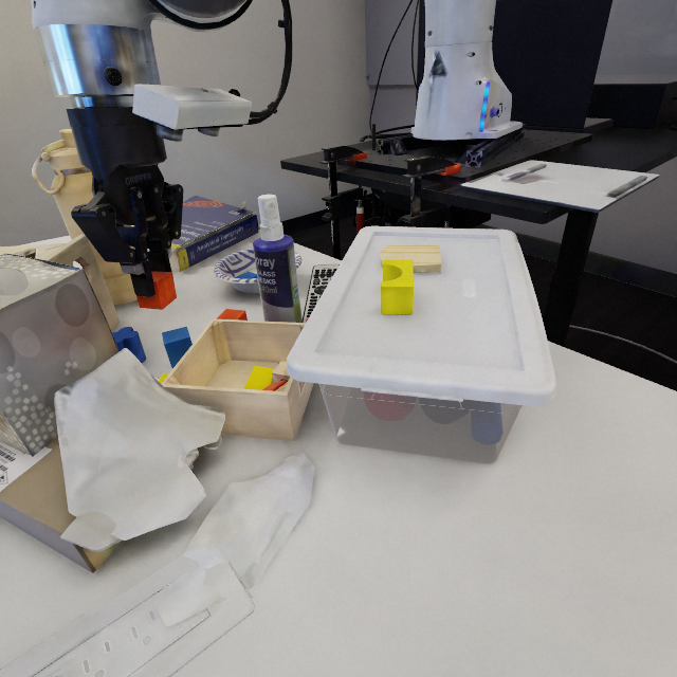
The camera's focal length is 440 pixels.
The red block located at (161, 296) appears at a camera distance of 17.9 inches.
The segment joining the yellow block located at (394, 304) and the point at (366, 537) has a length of 7.8 inches.
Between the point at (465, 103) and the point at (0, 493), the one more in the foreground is the point at (0, 493).
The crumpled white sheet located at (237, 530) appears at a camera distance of 13.9 inches.
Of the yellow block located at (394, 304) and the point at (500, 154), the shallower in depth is the yellow block located at (394, 304).
